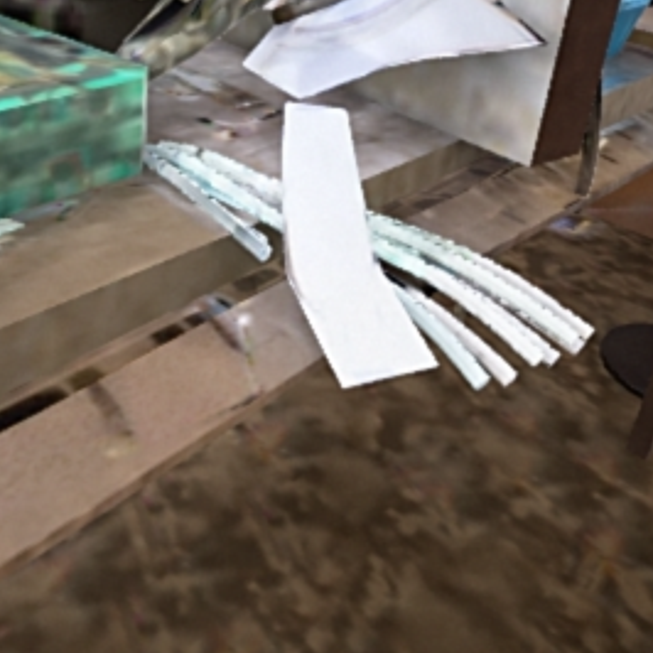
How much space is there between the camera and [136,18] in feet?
1.446

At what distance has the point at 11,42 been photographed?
38.0 cm

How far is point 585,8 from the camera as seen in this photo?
40.7 cm

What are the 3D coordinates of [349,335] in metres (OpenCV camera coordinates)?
(0.008, 0.001, 0.305)

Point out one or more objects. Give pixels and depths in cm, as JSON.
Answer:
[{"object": "green case", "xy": [18, 99], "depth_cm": 32.3}, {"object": "white bent strip", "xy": [327, 251], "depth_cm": 33.2}]

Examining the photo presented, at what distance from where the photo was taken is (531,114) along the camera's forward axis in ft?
1.420

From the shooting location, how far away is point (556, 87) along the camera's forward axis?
424 mm

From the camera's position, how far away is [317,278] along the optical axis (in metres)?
0.321

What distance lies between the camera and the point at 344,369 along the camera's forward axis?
0.293 meters

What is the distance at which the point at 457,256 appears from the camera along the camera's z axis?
35.6cm

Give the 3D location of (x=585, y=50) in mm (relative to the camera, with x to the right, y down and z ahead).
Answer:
(128, -139, 425)
